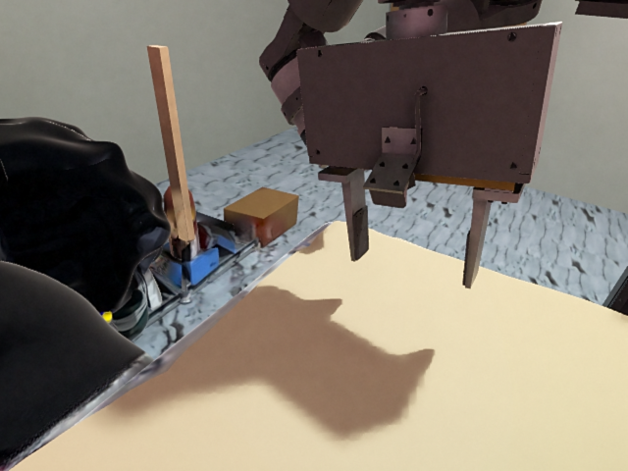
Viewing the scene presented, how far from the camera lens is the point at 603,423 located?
0.280 m

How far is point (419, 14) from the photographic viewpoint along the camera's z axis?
0.221 metres

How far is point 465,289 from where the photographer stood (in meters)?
0.396

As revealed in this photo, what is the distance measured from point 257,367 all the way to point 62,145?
0.867m

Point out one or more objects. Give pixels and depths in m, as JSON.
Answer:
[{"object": "brown box", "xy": [266, 216], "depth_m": 1.659}]

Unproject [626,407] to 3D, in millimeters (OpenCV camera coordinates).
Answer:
(238, 131, 292)

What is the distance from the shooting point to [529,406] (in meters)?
0.287

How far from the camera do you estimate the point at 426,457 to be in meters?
0.251

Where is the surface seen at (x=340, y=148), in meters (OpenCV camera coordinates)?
(0.019, -0.064, 0.283)

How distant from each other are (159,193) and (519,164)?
1.099 m

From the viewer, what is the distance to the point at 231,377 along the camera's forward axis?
29.2 centimetres

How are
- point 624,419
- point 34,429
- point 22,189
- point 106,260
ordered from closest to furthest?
point 624,419
point 34,429
point 22,189
point 106,260

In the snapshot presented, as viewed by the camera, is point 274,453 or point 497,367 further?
point 497,367

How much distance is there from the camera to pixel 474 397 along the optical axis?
0.291 m

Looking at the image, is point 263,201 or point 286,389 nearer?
point 286,389

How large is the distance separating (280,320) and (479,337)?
7.05 inches

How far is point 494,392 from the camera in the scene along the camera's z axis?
0.295m

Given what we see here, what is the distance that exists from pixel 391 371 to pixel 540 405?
0.112 m
